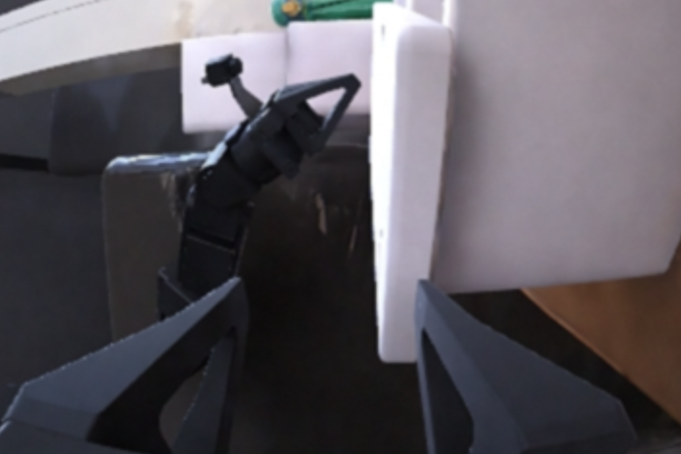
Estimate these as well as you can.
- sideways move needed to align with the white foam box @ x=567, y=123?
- Probably 3.8 inches to the right.
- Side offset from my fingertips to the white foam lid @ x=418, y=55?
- It comes to 1.0 inches to the right.
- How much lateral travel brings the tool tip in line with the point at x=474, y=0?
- Looks like 2.0 inches to the right.
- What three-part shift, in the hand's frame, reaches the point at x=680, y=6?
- 5.9 inches to the right, 3.8 inches up and 2.5 inches forward.
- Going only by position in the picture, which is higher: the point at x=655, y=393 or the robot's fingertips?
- The robot's fingertips are higher in the picture.
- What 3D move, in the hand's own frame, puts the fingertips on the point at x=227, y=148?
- Shift 4.9 inches to the left, 2.6 inches down and 12.3 inches forward.
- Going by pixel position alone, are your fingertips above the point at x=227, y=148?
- No.
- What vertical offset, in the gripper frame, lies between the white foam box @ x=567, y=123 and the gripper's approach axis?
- Target offset 1.4 inches up.
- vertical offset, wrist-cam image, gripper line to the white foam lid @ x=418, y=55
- Approximately 2.6 inches up.
